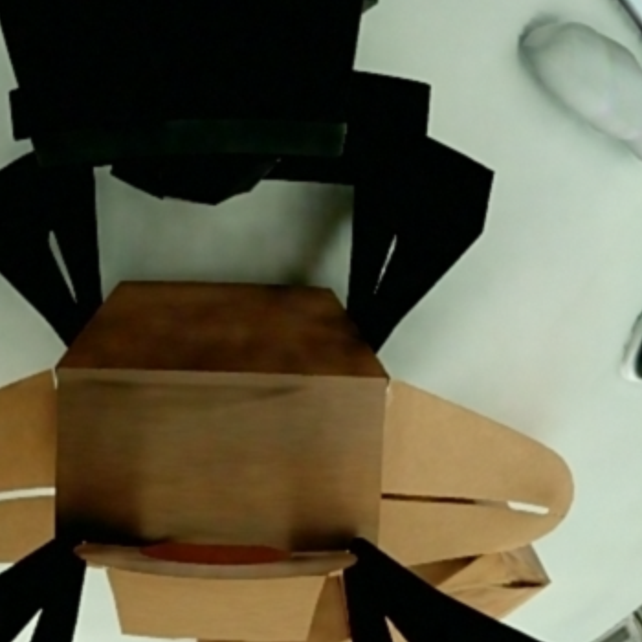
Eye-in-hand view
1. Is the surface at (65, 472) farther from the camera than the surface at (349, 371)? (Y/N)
N.
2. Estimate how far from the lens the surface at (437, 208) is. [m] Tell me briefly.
That's 0.102 metres.
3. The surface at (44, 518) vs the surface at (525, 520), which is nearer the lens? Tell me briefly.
The surface at (44, 518) is closer to the camera.
